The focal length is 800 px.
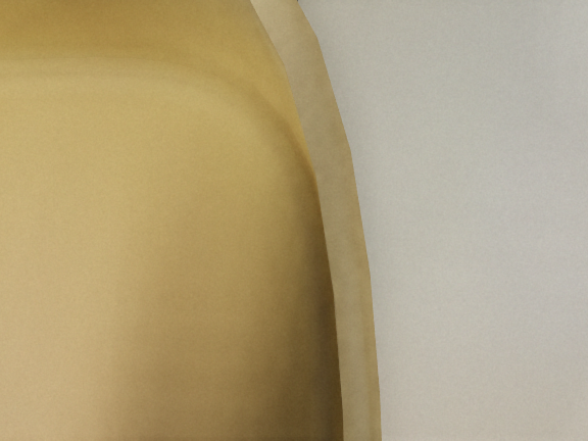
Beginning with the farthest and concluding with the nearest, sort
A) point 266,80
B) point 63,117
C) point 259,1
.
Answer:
point 63,117 > point 266,80 > point 259,1

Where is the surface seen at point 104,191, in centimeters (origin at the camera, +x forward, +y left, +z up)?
(10.9, 2.6, 0.4)

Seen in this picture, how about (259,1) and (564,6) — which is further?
(564,6)

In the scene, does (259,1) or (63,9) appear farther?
(63,9)

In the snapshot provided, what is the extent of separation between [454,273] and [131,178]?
1.79 inches

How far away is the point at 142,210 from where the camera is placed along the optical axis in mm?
108

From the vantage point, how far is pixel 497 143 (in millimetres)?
105

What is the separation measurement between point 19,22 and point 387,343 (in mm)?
63

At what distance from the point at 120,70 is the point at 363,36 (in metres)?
0.03

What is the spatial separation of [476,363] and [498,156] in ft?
0.09

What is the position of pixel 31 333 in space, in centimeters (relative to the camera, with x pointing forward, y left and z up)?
(11.0, 3.6, -1.6)

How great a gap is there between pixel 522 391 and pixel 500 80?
0.04 metres

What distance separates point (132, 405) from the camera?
0.11 m

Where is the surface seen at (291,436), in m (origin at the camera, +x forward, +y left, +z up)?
(0.103, 0.000, -0.028)

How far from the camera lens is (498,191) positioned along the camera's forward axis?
0.10 m

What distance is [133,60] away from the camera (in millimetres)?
107

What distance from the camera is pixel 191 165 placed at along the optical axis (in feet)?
0.35

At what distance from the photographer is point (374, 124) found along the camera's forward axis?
10.7 cm

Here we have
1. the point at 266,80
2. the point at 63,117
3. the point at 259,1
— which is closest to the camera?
the point at 259,1

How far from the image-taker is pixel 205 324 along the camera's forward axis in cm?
10.6

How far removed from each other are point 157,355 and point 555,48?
66mm

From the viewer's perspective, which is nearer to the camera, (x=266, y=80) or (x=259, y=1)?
(x=259, y=1)

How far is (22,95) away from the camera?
4.39 inches
